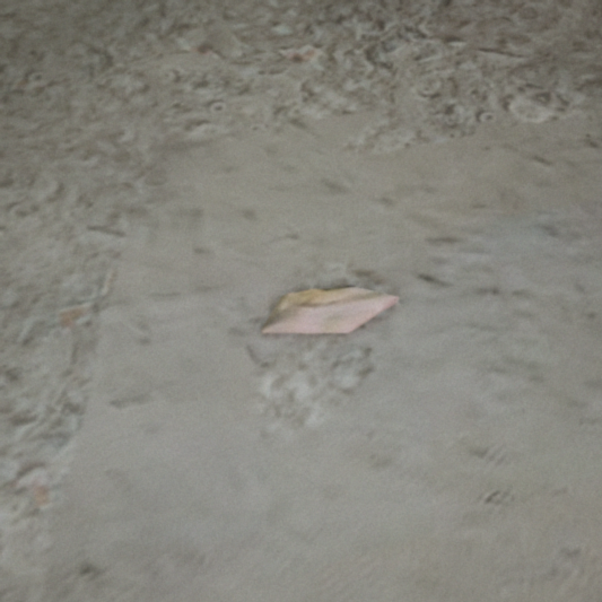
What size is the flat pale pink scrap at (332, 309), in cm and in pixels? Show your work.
True span ≈ 8.4 cm
Edges: (273, 309), (385, 309)
Apparent span = 385 − 273 = 112 px
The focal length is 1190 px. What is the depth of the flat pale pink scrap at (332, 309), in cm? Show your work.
Distance from the camera = focal length × true span / apparent span = 1190 × 8.4 / 112 = 89.2 cm
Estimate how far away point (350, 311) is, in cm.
89.2
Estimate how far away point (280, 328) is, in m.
0.88
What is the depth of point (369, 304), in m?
0.90
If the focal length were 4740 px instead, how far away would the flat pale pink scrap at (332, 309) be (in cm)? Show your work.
Distance from the camera = focal length × true span / apparent span = 4740 × 8.4 / 112 = 355.5 cm
